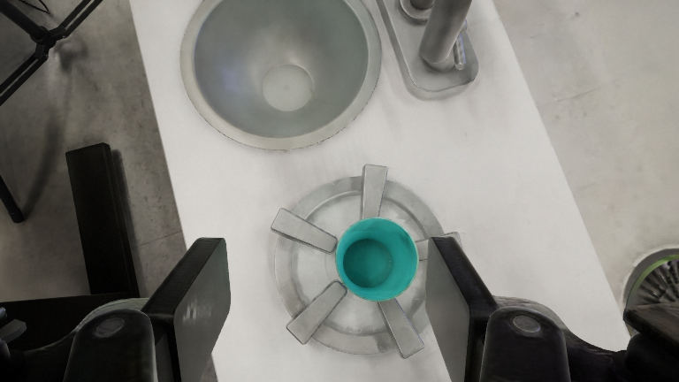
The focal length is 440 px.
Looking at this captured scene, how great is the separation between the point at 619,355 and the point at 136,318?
3.18 inches

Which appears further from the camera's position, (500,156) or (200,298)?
(500,156)

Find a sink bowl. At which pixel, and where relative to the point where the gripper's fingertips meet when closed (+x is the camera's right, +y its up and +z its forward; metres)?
(255, 96), offset (-0.077, 0.110, 0.301)

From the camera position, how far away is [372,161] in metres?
0.355

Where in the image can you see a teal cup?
(384,246)

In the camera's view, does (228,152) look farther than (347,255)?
Yes

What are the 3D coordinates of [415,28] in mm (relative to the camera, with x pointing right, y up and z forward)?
(62, 133, 362)

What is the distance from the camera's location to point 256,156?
353mm

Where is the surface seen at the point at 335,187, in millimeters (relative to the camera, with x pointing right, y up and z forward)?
(-3, 3, 338)

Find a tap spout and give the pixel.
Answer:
[440, 31]

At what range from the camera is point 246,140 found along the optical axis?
0.351m

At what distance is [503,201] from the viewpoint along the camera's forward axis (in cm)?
35.1

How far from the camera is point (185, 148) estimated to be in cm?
35.3

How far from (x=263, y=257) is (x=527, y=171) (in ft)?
0.720

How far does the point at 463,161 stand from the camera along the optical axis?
14.05 inches

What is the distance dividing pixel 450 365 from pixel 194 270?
0.059m

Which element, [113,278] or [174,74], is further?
[113,278]

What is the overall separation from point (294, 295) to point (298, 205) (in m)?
0.066

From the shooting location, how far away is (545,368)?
0.063m

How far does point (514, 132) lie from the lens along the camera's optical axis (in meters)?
0.363
